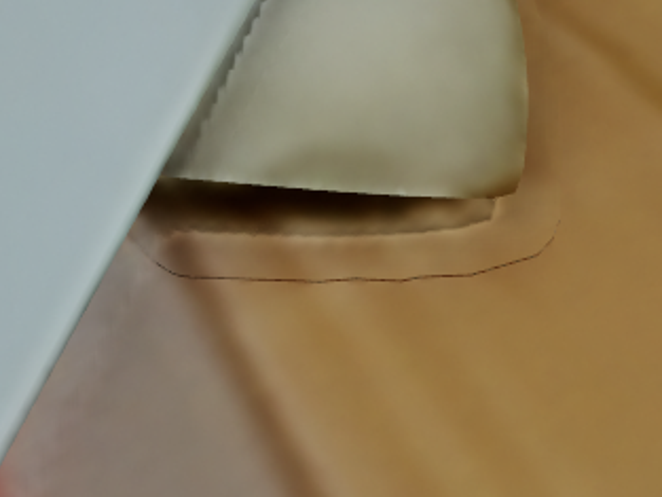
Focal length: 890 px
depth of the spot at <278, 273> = 178 millimetres
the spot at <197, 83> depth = 136 millimetres
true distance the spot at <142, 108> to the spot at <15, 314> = 34 millimetres
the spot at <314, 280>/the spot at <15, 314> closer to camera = the spot at <15, 314>
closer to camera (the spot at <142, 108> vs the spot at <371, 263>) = the spot at <142, 108>
